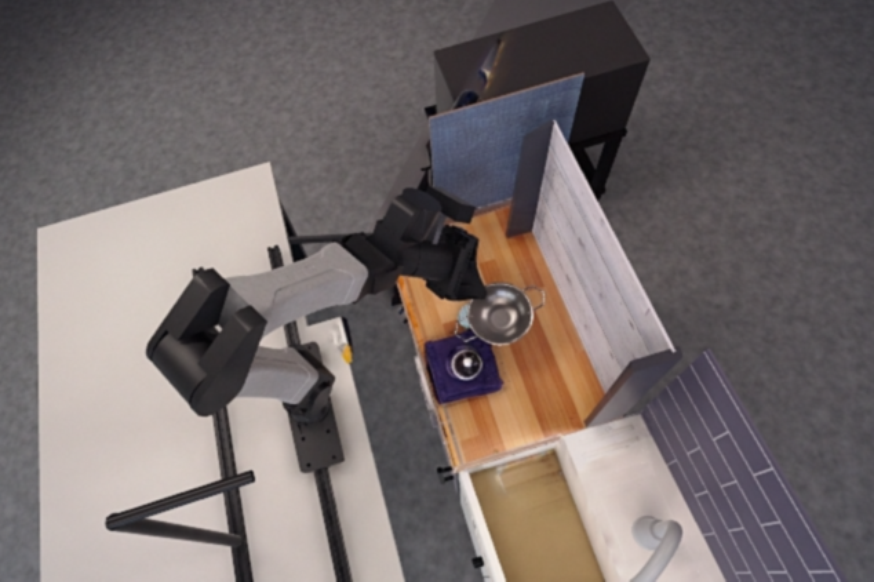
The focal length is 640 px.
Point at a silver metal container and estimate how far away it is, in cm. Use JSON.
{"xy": [501, 315], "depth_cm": 99.4}
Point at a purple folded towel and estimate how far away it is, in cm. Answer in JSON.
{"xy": [445, 385], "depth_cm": 99.8}
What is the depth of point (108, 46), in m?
2.203
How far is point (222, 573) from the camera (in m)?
0.930
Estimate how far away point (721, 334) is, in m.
1.529
